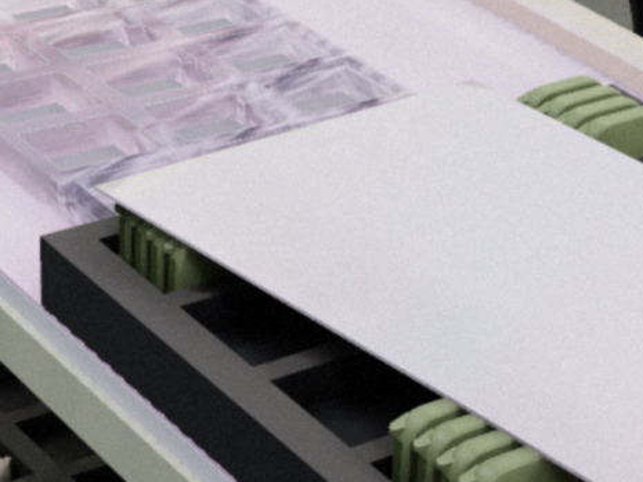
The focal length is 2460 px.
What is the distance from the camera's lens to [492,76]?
1374mm

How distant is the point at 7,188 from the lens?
1226 millimetres

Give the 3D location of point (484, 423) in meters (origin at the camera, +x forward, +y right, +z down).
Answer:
(0.936, 0.062, 0.069)

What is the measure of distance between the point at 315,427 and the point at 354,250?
0.108m

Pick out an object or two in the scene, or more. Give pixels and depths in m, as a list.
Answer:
- white sheet (459,229): 1.073 m

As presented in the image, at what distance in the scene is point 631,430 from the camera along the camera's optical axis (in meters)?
0.932

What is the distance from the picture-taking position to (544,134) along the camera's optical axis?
1163mm

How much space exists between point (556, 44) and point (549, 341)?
1.486 ft

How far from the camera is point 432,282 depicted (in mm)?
1029

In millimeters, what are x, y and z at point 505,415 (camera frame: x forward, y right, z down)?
(937, 70, 66)

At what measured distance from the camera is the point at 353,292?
3.343ft

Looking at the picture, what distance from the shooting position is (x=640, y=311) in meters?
1.014

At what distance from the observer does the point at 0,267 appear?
115.3 cm
